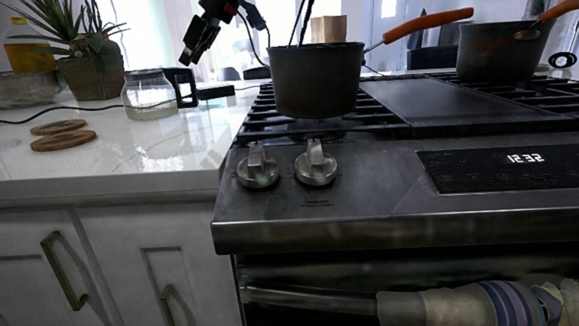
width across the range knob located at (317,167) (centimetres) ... 4.9
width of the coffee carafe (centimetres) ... 10.6
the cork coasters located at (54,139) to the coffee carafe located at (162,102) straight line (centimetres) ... 21.0
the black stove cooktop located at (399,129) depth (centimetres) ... 40.5
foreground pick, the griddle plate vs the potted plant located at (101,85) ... griddle plate
